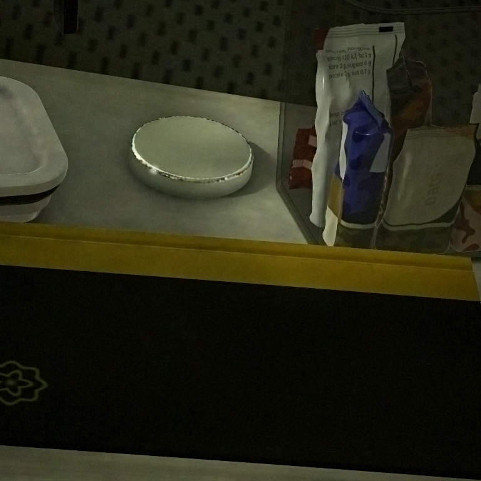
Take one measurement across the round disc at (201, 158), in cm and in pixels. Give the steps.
Actual size: about 6.4 cm
Edge pixels: (129, 148), (252, 165)
Size in the image = sqrt((252 - 129)^2 + (165 - 148)^2) = 124 px
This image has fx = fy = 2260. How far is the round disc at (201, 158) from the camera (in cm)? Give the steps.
Depth = focal length * actual size / size in the image = 2260 * 6.4 / 124 = 116.6 cm
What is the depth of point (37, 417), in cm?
91.4
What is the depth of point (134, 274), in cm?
100.6
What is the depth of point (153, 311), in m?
0.983
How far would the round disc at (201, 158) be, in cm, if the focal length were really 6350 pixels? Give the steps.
Depth = focal length * actual size / size in the image = 6350 * 6.4 / 124 = 327.7 cm
